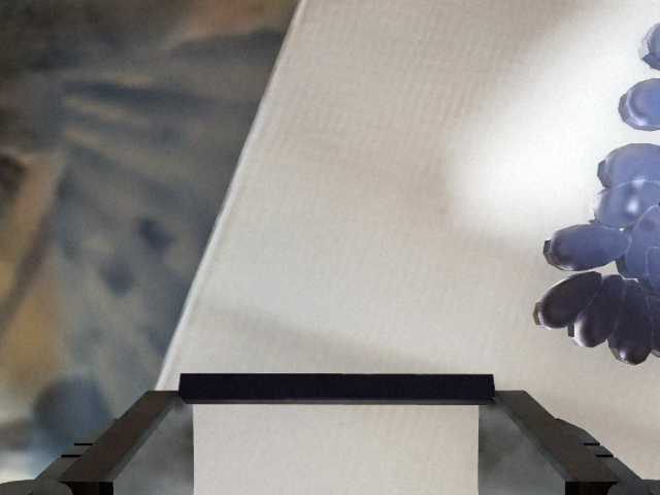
Which has the lower depth value, pixel [546, 53] or the long dark blue strip seen at [415, 390]?
The long dark blue strip seen at [415, 390], I think.
i need the depth for pixel [307, 83]
13.6 centimeters or so.
In this image, is pixel [222, 290] over 30 centimeters away from the camera? (yes/no)
No.
